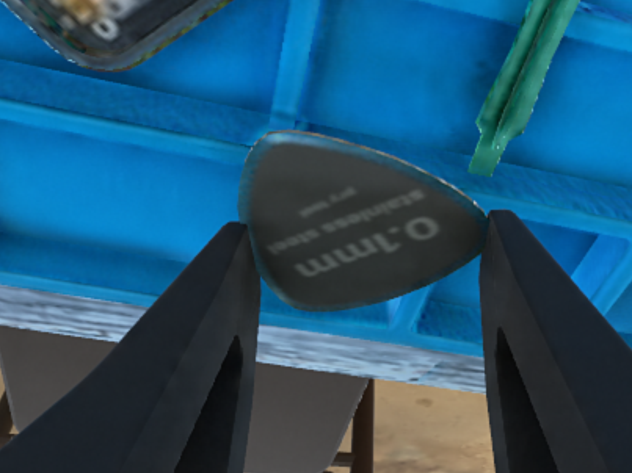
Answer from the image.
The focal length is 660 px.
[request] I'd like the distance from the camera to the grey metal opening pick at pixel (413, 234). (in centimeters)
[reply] The camera sees the grey metal opening pick at pixel (413, 234) at a depth of 8.7 cm.
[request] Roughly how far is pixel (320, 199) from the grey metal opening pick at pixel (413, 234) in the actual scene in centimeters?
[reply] The distance from pixel (320, 199) to the grey metal opening pick at pixel (413, 234) is 1.3 cm.
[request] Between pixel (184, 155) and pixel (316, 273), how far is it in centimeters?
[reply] Measured in 3D, the distance from pixel (316, 273) to pixel (184, 155) is 5.1 cm.
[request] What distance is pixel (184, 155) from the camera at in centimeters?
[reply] Pixel (184, 155) lies at roughly 13.3 cm from the camera.
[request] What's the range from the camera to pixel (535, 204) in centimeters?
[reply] The distance from the camera to pixel (535, 204) is 12.2 cm.
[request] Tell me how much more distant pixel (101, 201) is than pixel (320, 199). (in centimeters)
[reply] Subtracting the depth of pixel (320, 199) from that of pixel (101, 201) gives 6.0 cm.
